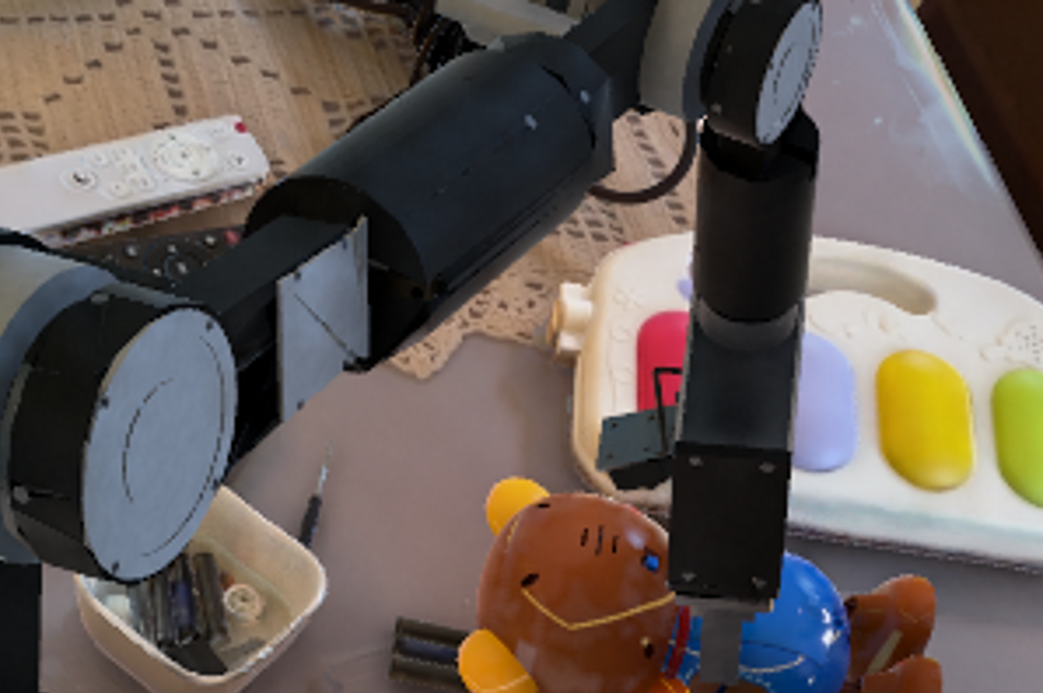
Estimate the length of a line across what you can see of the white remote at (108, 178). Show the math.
Actual span ≈ 4.3 cm
Edge pixels: (101, 144), (120, 230)
Apparent span = sqrt((120 - 101)^2 + (230 - 144)^2) = 88 px
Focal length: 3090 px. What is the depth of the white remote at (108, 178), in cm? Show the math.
Distance = focal length * actual span / apparent span = 3090 * 4.3 / 88 = 151.0 cm
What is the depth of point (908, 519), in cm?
142.6
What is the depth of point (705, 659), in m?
1.261
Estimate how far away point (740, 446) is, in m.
1.125
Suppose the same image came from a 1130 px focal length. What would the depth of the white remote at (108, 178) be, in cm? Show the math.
Distance = focal length * actual span / apparent span = 1130 * 4.3 / 88 = 55.2 cm
